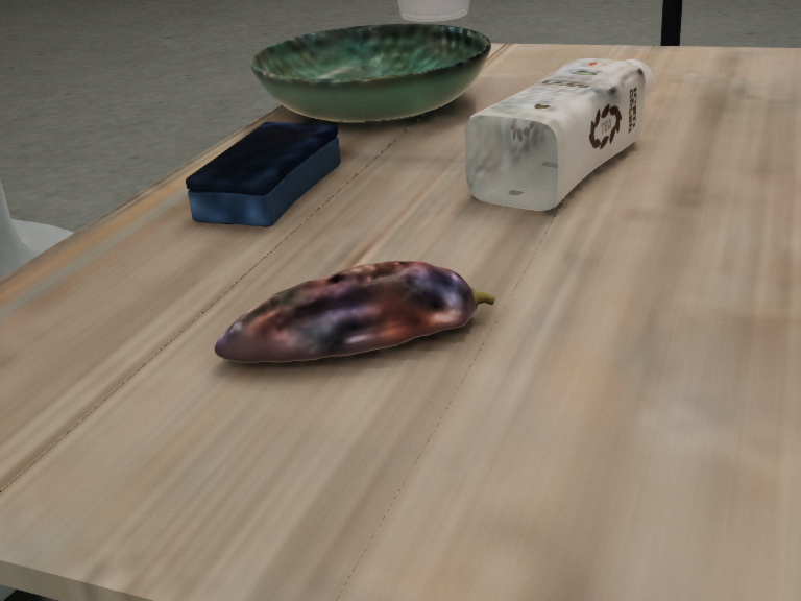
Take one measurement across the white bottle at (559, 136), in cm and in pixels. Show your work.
Physical size ≈ 7.3 cm
Edges: (531, 85), (582, 179)
Size in the image = √((582 − 531)² + (179 − 85)²) = 107 px
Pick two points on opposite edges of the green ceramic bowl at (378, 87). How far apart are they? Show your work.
Physical size ≈ 18.3 cm
Edges: (253, 73), (479, 73)
Size in the image = 479 − 253 = 226 px
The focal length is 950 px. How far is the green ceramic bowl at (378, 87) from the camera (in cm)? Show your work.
Depth = focal length × physical size ÷ size in the image = 950 × 18.3 ÷ 226 = 76.9 cm
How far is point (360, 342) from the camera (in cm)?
44.2
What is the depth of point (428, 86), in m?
0.74
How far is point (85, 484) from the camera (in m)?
0.38
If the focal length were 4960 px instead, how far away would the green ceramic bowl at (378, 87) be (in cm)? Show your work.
Depth = focal length × physical size ÷ size in the image = 4960 × 18.3 ÷ 226 = 401.6 cm
